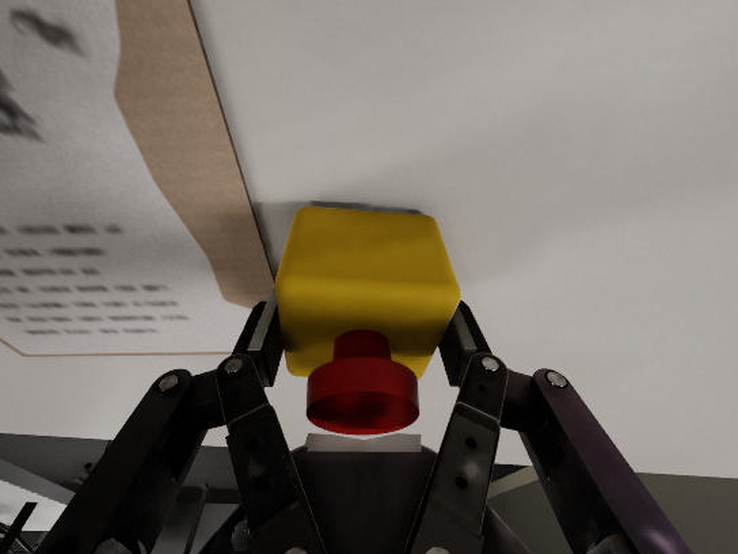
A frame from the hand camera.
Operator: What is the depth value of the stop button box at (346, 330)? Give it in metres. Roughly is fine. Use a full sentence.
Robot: The z-distance from the camera to the stop button box at (346, 330) is 0.12 m.
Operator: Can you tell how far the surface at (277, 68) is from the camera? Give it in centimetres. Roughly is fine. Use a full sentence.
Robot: The z-distance from the camera to the surface at (277, 68) is 10 cm.
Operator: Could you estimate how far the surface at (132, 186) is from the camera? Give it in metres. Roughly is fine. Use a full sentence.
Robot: The surface at (132, 186) lies at roughly 0.13 m from the camera.
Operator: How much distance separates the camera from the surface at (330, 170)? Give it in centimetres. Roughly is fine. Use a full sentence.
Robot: From the lens, the surface at (330, 170) is about 13 cm away.
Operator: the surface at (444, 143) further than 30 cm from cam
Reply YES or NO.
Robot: NO
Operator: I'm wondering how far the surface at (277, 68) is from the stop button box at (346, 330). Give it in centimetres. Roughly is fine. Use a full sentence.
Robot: The segment joining the stop button box at (346, 330) and the surface at (277, 68) has a length of 10 cm.
